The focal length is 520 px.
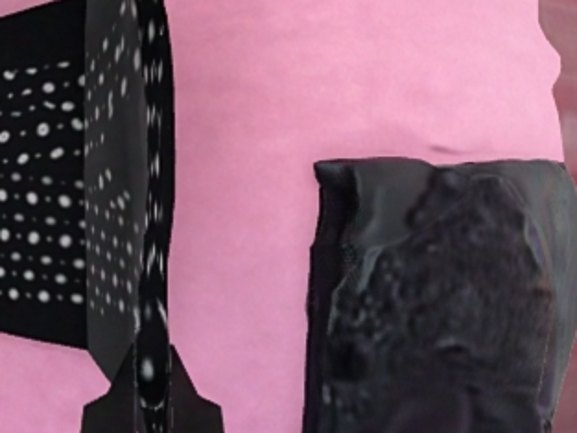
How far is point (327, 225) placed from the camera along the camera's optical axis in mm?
361

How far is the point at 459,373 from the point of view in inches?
13.64

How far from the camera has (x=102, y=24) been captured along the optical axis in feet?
0.760

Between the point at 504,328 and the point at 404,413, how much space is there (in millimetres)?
91

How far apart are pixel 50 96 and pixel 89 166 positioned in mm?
59

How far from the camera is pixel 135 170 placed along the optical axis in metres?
0.186

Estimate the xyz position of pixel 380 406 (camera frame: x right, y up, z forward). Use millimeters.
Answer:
(70, -133, 355)

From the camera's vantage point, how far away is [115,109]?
0.210m

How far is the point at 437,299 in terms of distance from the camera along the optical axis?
1.136 feet

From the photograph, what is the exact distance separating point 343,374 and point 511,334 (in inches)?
4.99

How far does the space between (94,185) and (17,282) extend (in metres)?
0.095

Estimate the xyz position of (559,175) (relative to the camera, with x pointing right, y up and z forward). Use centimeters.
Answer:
(22.1, 2.8, 38.7)

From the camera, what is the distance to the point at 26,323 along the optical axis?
28.4 centimetres

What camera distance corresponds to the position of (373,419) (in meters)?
0.356

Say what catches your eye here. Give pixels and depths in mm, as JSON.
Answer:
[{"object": "black dress", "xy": [17, 124], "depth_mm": 283}, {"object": "folded dark garment", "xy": [452, 369], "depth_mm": 348}]
